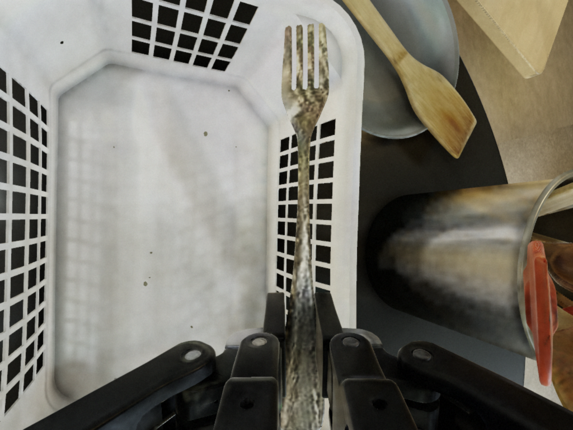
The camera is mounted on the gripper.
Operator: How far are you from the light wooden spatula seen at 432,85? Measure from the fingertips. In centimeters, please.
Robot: 31.2 centimeters
